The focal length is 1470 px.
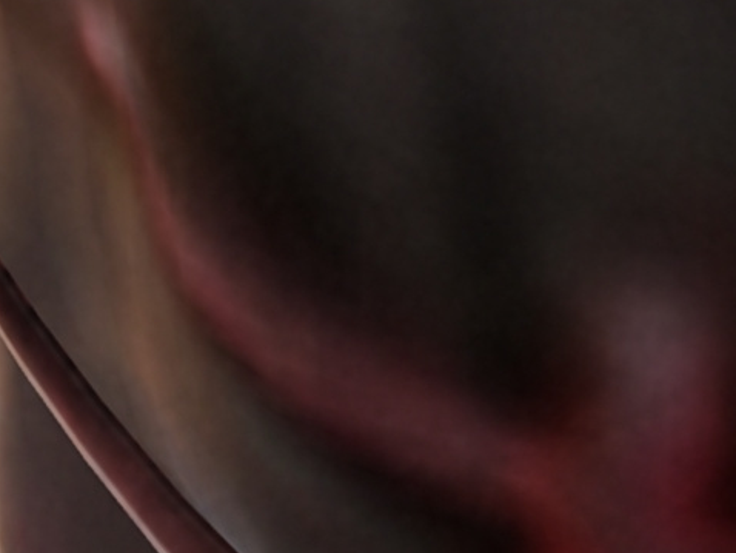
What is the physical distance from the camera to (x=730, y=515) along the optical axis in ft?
0.27

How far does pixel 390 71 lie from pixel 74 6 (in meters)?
0.05

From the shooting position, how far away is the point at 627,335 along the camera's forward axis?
0.08 m

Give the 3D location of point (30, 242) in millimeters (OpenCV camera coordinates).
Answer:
(-35, -3, 149)

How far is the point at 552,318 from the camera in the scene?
0.09m

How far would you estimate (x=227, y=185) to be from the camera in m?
0.10

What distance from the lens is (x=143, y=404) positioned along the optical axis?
0.441ft

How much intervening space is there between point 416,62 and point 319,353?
0.064ft

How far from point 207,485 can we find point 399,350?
3.1 centimetres

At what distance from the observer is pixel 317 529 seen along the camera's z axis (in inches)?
3.89

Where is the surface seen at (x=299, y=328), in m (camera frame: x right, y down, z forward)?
(-0.004, 0.003, 0.096)

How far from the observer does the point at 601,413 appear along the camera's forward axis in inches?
3.30

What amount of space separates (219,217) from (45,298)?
53 millimetres

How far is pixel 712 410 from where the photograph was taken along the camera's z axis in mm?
81

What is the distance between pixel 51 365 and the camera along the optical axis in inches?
3.47

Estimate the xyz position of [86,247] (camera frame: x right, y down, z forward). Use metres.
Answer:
(-0.027, -0.003, 0.139)

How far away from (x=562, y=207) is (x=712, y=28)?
13 millimetres
